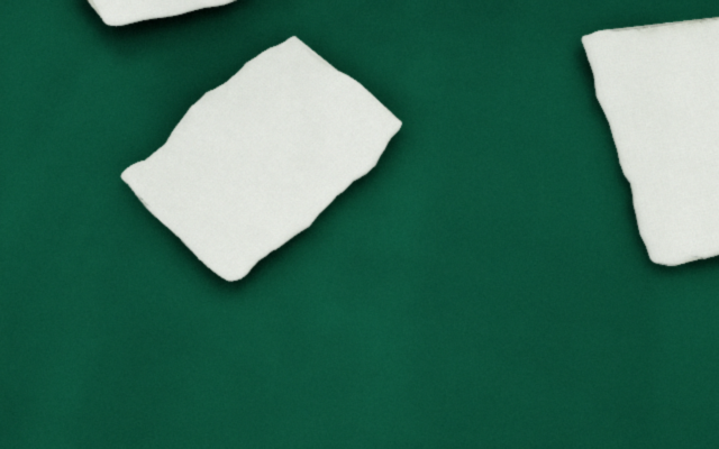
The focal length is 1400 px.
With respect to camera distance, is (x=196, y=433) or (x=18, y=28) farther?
(x=18, y=28)

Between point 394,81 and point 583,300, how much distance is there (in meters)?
0.082

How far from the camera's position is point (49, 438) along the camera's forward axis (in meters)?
0.356

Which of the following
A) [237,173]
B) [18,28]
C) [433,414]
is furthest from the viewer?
[18,28]

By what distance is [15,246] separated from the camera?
0.378 metres

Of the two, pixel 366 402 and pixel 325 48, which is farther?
pixel 325 48

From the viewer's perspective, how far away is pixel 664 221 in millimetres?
368

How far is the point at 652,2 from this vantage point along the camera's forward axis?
401 millimetres

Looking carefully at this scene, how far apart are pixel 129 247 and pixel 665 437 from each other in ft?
0.489

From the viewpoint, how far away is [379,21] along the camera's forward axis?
40.1 centimetres

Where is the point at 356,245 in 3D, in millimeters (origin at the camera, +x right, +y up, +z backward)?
(-1, -6, -374)

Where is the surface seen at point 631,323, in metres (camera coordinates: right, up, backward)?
(0.071, -0.026, -0.363)

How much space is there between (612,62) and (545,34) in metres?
0.022

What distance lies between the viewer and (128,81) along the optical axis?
39.6cm

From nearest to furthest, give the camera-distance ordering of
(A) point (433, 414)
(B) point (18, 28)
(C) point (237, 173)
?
(A) point (433, 414), (C) point (237, 173), (B) point (18, 28)

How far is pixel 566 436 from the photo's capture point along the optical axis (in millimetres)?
352

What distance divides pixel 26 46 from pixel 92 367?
10.0cm

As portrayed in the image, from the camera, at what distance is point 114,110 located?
1.289ft

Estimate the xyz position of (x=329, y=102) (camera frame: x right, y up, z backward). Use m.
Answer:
(-0.008, 0.034, -0.384)

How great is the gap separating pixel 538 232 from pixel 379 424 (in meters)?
0.068

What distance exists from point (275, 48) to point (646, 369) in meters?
0.134

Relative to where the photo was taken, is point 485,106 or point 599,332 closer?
point 599,332

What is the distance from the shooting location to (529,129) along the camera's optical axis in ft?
1.267
